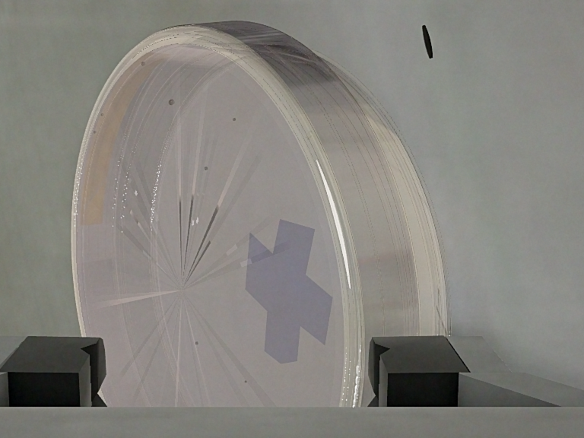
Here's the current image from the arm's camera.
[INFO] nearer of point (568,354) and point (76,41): point (568,354)
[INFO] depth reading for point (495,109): 128 mm
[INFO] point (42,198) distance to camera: 257 mm
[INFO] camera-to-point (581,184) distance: 118 mm
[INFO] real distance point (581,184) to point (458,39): 29 mm
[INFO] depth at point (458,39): 132 mm
